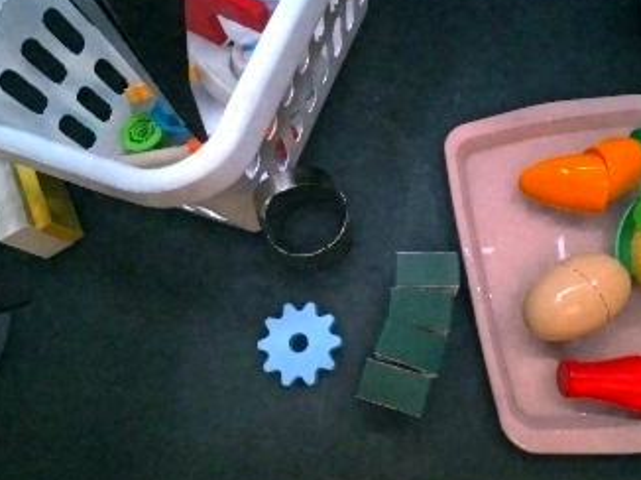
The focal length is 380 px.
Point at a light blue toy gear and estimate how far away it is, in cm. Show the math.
Location: (280, 357)
Edge pixels: (258, 344), (341, 344)
Span in the image = 341 − 258 = 83 px
Physical span ≈ 5.4 cm
Depth = focal length × physical span / span in the image = 380 × 5.4 / 83 = 24.7 cm
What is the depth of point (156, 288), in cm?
27.5
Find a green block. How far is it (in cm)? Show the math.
Location: (431, 349)
Edge pixels: (377, 337), (444, 359)
Span in the image = √((444 − 377)² + (359 − 337)²) = 71 px
Physical span ≈ 3.8 cm
Depth = focal length × physical span / span in the image = 380 × 3.8 / 71 = 20.3 cm
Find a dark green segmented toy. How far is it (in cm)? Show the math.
Location: (388, 386)
Edge pixels: (359, 376), (427, 397)
Span in the image = √((427 − 359)² + (397 − 376)²) = 71 px
Physical span ≈ 3.7 cm
Depth = focal length × physical span / span in the image = 380 × 3.7 / 71 = 19.8 cm
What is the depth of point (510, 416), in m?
0.213
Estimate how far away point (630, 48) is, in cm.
28.2
